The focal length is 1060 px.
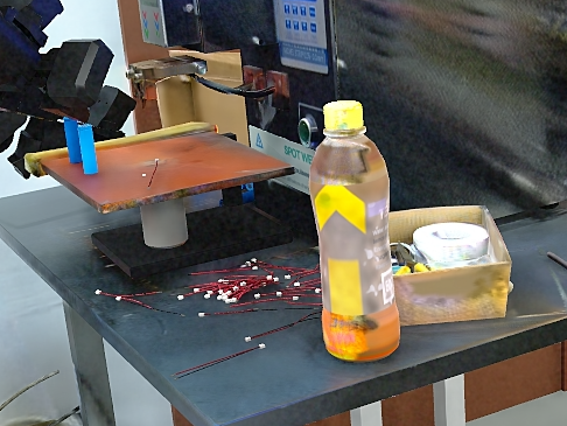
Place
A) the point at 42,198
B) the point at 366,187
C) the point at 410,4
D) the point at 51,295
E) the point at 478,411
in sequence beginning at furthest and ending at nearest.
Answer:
the point at 478,411 → the point at 51,295 → the point at 42,198 → the point at 410,4 → the point at 366,187

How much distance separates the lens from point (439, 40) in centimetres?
108.8

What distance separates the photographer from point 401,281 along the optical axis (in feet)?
3.030

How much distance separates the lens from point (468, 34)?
1.104m

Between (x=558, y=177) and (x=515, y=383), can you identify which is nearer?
(x=558, y=177)

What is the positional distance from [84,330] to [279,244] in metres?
0.423

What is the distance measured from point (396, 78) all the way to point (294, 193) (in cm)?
18.7

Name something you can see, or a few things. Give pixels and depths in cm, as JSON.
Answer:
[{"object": "spot welder electrodes", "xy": [137, 72], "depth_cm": 111.1}, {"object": "orange-topped stand", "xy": [208, 235], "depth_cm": 119.4}, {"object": "tea bottle", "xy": [359, 320], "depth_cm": 85.5}, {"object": "white tape roll", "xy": [456, 236], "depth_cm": 105.9}]

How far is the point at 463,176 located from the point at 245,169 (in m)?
0.241

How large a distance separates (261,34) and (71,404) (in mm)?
957

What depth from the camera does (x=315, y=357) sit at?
2.922 ft

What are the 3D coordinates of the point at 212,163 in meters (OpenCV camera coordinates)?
(-0.073, -0.051, 1.112)

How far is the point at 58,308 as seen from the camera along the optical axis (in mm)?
1803

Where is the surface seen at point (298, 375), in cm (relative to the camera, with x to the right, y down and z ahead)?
(1.2, 13.2, 86.1)

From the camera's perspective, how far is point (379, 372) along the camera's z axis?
85.2 centimetres

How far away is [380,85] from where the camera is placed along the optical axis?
106.7 cm

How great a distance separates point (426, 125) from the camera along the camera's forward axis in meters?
1.104

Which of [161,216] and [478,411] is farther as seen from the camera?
[478,411]
